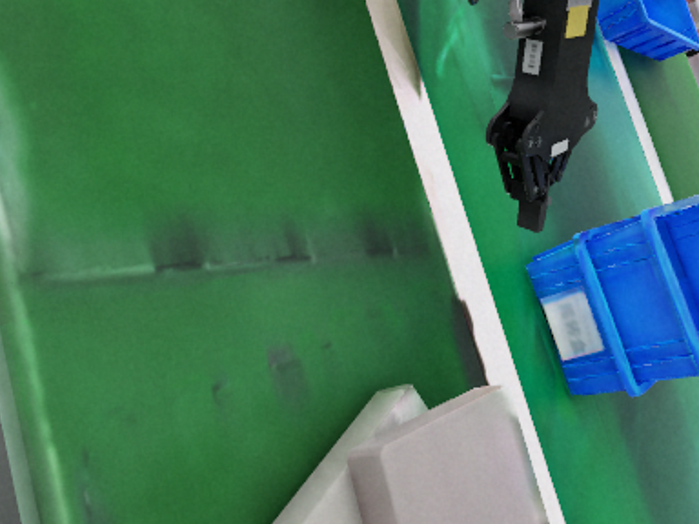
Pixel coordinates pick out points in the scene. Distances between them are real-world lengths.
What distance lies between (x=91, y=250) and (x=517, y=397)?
333 mm

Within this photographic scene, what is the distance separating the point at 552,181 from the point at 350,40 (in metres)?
0.206

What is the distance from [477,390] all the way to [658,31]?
2.055 ft

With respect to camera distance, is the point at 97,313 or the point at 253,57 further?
the point at 253,57

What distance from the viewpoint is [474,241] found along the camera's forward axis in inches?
21.87

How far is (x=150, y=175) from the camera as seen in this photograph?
38.6 cm

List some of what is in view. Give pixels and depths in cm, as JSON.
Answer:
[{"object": "blue plastic bin", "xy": [659, 282], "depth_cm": 50.9}, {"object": "pale rectangular box", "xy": [472, 453], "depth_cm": 40.6}]

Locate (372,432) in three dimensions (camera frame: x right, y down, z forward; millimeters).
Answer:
(14, 95, 401)

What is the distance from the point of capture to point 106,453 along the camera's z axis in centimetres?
33.8

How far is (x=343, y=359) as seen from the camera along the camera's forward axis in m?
0.438

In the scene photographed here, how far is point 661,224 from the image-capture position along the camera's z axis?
665 mm

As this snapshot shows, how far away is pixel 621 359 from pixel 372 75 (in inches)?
11.68

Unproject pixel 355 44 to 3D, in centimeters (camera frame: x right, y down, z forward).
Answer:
(0.5, -16.8, 52.5)

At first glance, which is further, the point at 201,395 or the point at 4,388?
the point at 201,395

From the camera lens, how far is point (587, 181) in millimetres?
717

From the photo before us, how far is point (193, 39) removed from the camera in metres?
0.427

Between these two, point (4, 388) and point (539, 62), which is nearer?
point (4, 388)

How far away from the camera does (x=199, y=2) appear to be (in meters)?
0.437
